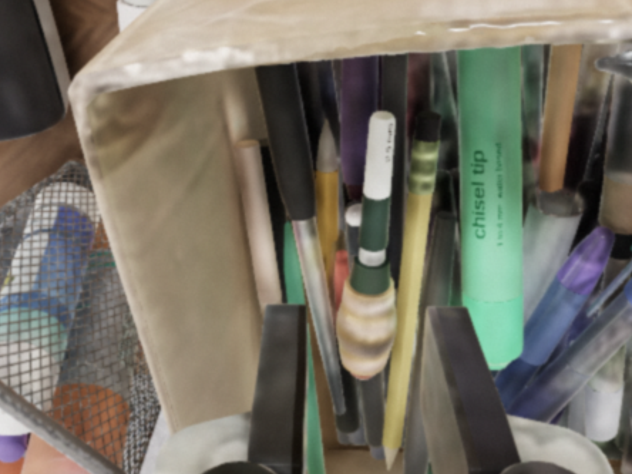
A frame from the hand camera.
I want to know how far the yellow pencil at (417,182) is from the camera.
[A] 30.2 centimetres
[B] 8.4 centimetres
[C] 19.7 centimetres
[D] 12.9 centimetres
[C]
I need the actual distance from point (2,165) to the yellow pencil at (417,182), not the on-screen one.
[A] 7.9 centimetres
[B] 17.0 centimetres
[B]
Say whether the green highlighter at (478,117) is located less than 10 centimetres from the camera that shot this.
[A] Yes
[B] No
[B]
Depth to point (319,362), please.
[A] 30.2 centimetres
[B] 57.5 centimetres
[A]
Which is nearer to us in this shot, point (461,194) or point (76,83)?
[A] point (76,83)
[B] point (461,194)
[A]
Measure the straight-line distance from point (319,362) to the green highlighter at (478,117).
[A] 14.8 centimetres
[B] 30.3 centimetres
[A]
how far away is point (168,400) from point (487,192)
[A] 5.1 centimetres
[B] 10.0 centimetres
[C] 38.3 centimetres
[D] 19.5 centimetres
[B]
